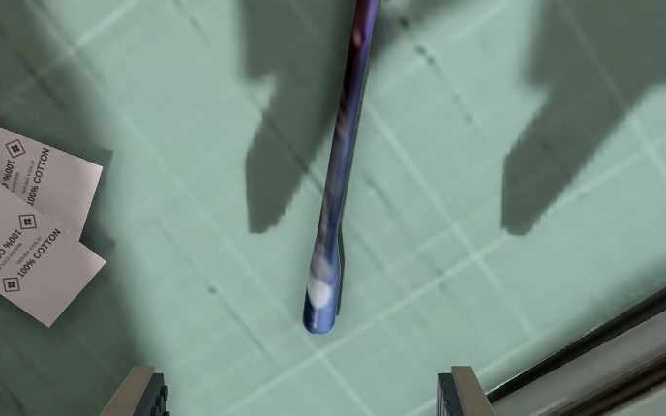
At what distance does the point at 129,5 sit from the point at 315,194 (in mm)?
63

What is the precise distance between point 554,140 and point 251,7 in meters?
0.080

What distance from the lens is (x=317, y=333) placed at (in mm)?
203

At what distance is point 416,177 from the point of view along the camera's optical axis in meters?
0.195

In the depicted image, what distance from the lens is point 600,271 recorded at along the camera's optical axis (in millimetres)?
202

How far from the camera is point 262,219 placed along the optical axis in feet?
0.653

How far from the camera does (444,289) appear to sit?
205 millimetres

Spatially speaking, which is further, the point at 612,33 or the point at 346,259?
the point at 346,259

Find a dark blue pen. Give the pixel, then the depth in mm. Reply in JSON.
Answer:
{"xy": [324, 254], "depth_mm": 196}

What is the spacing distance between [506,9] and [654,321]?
9.1 cm

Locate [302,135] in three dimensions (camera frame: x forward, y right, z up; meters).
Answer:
(0.192, -0.007, 0.018)

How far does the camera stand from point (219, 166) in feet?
0.639

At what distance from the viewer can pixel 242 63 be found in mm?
186

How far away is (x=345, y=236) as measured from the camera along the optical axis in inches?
7.88

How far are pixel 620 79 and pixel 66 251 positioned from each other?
142 mm

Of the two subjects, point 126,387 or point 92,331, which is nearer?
point 126,387

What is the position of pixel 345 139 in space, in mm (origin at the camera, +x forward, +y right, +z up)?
(187, 3, 16)
